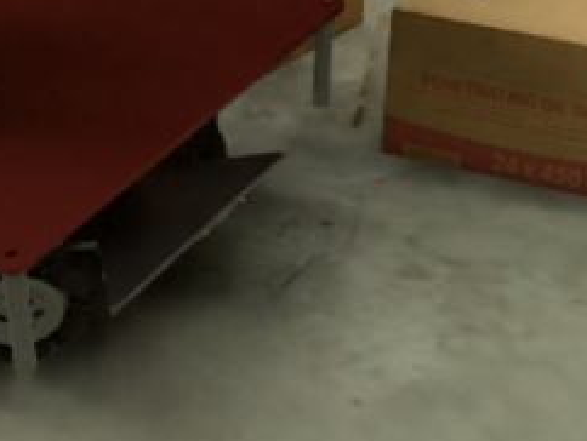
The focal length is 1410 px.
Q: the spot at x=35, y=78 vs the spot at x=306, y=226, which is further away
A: the spot at x=306, y=226
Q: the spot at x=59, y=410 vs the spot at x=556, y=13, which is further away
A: the spot at x=556, y=13
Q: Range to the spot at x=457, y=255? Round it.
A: 1.6 m
